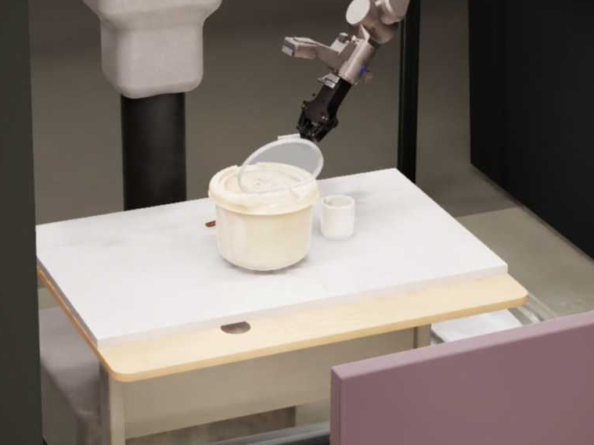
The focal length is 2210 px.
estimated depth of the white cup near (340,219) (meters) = 4.19
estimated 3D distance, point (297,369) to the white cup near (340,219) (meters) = 0.30
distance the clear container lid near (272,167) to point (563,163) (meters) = 1.92
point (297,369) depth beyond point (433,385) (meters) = 1.73
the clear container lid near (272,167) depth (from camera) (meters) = 3.97
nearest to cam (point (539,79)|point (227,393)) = point (227,393)
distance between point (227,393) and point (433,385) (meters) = 1.72
